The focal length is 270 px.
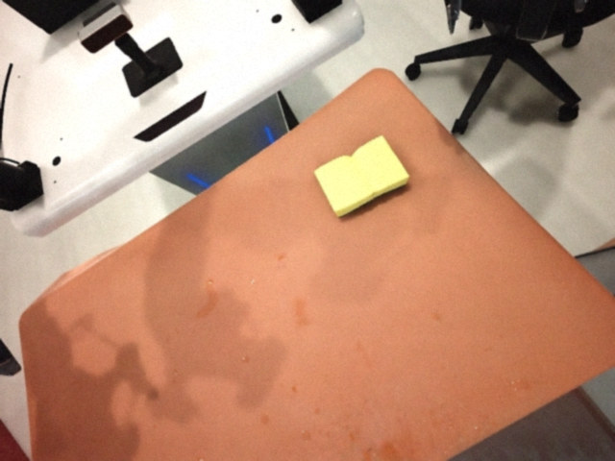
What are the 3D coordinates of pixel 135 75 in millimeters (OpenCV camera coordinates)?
(-317, -285, 488)

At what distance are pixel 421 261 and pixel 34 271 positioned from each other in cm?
194.9

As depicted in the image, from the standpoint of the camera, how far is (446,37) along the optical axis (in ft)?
4.039

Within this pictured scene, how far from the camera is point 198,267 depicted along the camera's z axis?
403mm

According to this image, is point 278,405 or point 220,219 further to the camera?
point 220,219

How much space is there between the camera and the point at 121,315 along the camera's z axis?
0.412 metres

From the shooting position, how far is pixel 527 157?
3.280ft

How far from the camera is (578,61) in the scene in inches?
41.60

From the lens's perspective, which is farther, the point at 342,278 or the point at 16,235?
the point at 16,235

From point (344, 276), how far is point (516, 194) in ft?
3.184

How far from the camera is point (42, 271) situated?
4.611 ft

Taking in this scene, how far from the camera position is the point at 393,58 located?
1268 millimetres

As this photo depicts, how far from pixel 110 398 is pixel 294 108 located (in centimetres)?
128.8

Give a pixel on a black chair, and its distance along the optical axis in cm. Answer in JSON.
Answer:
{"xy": [512, 33], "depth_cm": 92.2}

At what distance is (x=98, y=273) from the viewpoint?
44.7 centimetres

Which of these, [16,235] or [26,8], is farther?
[16,235]

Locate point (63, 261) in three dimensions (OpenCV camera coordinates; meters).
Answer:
(-1.277, 0.164, 1.390)

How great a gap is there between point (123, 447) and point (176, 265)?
24.6 cm
